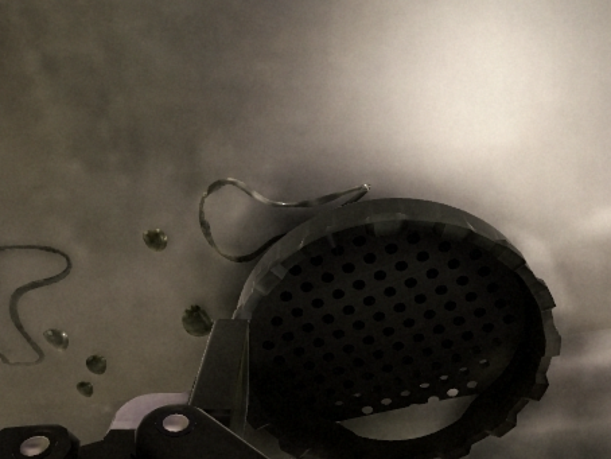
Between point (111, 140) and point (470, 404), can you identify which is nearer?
point (111, 140)

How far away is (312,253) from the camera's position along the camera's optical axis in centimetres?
14.5

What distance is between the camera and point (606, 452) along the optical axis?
181 millimetres

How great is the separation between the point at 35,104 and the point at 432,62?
3.13 inches

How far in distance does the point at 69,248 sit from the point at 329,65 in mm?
70

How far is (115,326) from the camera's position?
17.3 cm

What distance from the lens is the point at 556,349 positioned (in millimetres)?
163

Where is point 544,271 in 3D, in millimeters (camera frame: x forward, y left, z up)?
(168, -55, -10)

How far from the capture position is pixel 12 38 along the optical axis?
140 mm

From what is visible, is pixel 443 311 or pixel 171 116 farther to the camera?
pixel 443 311

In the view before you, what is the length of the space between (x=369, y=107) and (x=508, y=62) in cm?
2.9

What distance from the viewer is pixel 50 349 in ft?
0.578

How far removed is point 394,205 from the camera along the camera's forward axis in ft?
0.491

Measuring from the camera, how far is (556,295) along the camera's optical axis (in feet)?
0.563

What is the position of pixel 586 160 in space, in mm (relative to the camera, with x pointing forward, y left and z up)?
(155, -60, 15)

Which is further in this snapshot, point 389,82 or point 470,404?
point 470,404

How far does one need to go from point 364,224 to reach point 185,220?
0.041 metres

